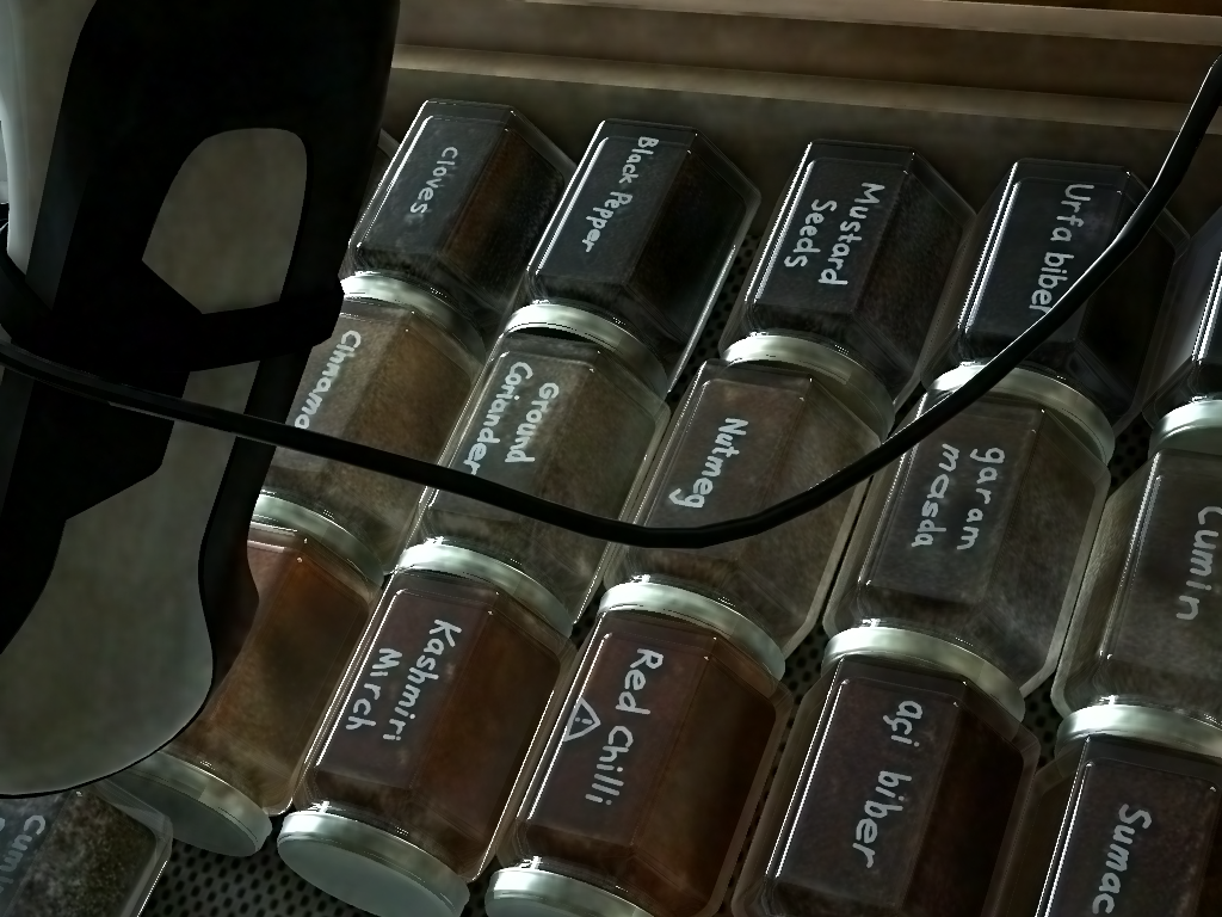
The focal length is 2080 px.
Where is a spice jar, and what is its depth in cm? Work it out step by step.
Pixel: (625, 782)
Edges: (603, 889), (698, 627)
Size in pixels = √((698 - 603)² + (889 - 627)²) = 279 px
Physical size ≈ 8.7 cm
Depth = focal length × physical size / size in pixels = 2080 × 8.7 / 279 = 64.9 cm
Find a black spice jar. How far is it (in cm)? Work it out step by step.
Pixel: (667, 257)
Edges: (559, 201), (724, 281)
Size in pixels = √((724 - 559)² + (281 - 201)²) = 183 px
Physical size ≈ 6.8 cm
Depth = focal length × physical size / size in pixels = 2080 × 6.8 / 183 = 77.3 cm
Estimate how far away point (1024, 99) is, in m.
0.720
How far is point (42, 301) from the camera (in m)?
0.388
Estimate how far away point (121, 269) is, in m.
0.382
